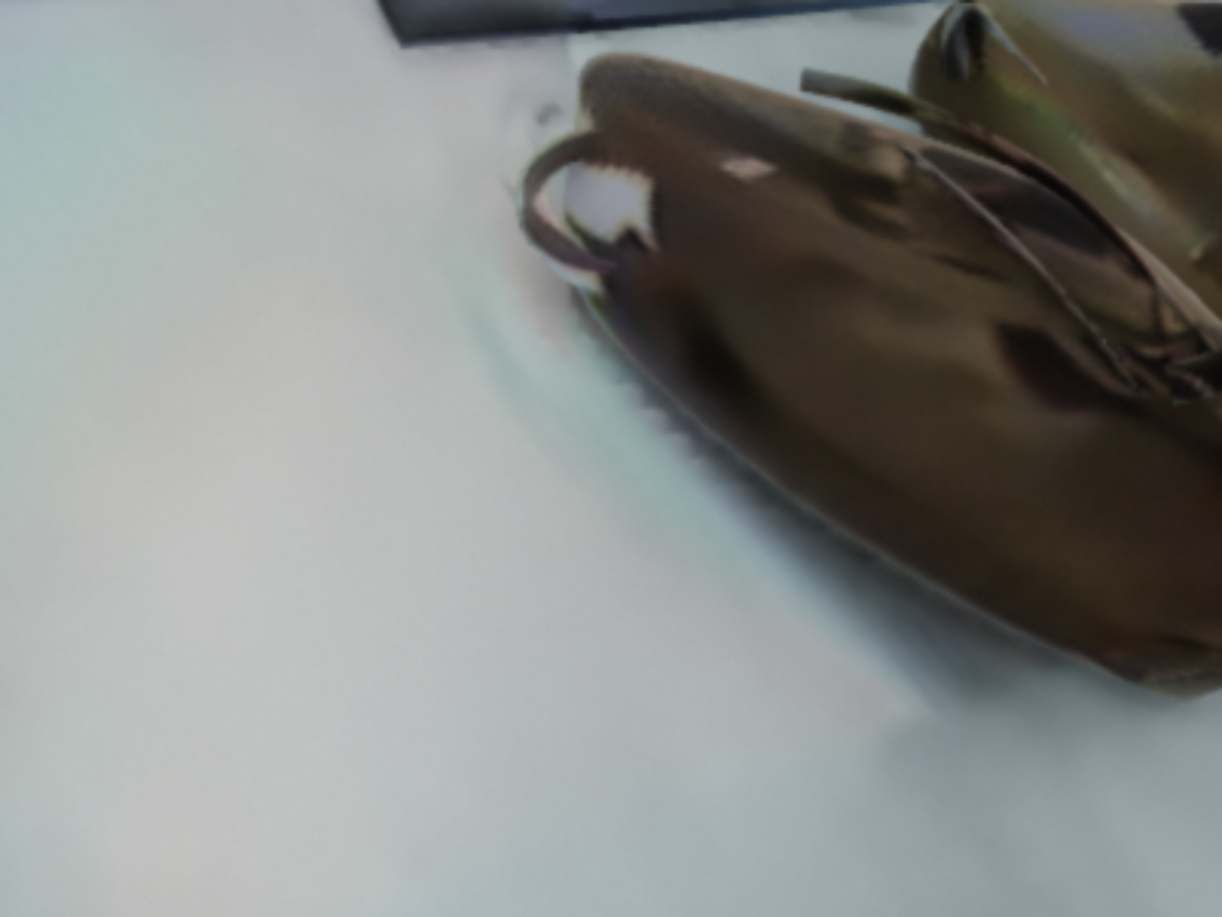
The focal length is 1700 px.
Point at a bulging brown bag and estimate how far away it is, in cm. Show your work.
Location: (960, 447)
Edge pixels: (895, 565), (1089, 199)
Apparent span = √((1089 − 895)² + (565 − 199)²) = 414 px
Real span ≈ 21.1 cm
Depth = focal length × real span / apparent span = 1700 × 21.1 / 414 = 86.6 cm
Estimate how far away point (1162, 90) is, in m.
0.965
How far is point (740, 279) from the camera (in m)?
0.866
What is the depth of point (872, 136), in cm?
88.6
